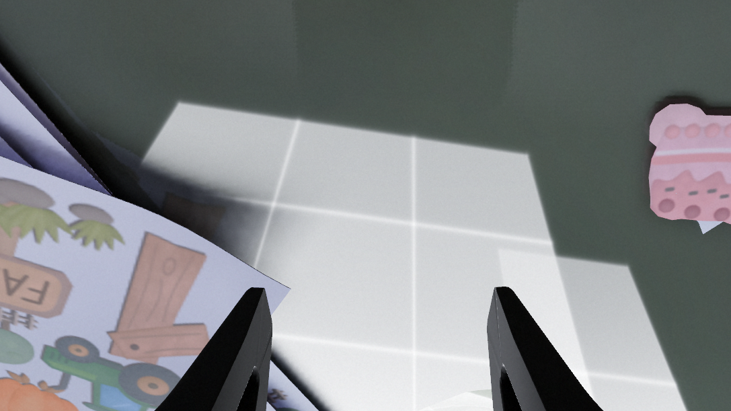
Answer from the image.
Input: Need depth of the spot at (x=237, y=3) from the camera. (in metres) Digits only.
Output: 0.127
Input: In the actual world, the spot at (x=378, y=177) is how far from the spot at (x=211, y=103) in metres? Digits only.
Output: 0.047
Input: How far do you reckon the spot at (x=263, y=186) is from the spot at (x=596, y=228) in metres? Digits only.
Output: 0.094
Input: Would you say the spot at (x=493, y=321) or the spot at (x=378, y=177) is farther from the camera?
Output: spot at (x=378, y=177)
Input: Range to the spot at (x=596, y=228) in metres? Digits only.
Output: 0.161
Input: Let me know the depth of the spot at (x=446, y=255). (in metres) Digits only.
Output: 0.171
